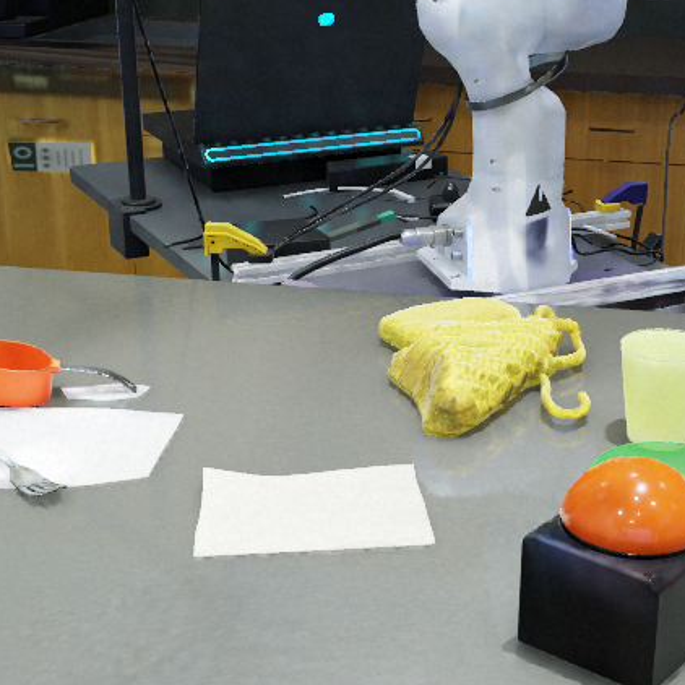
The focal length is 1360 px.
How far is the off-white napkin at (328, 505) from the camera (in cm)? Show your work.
Actual size ≈ 16.5 cm
Edges: (201, 512), (423, 501)
Size in pixels = √((423 − 201)² + (512 − 501)²) = 222 px
Distance from the camera = focal length × actual size / size in pixels = 1360 × 16.5 / 222 = 101.1 cm
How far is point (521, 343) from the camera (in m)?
1.241
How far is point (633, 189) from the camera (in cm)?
199.5
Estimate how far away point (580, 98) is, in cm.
295.7
